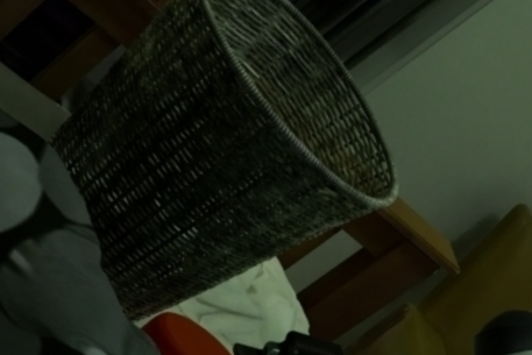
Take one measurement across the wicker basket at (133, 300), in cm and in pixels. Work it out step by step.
True span ≈ 24.2 cm
Edge pixels: (156, 16), (270, 259)
Apparent span = √((270 - 156)² + (259 - 16)²) = 268 px
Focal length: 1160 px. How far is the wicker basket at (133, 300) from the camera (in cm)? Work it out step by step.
Depth = focal length · true span / apparent span = 1160 · 24.2 / 268 = 104.7 cm
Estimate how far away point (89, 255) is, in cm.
93.6
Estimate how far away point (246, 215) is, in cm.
99.3
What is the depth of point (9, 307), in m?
0.863
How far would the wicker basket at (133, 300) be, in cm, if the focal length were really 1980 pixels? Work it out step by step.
Depth = focal length · true span / apparent span = 1980 · 24.2 / 268 = 178.8 cm
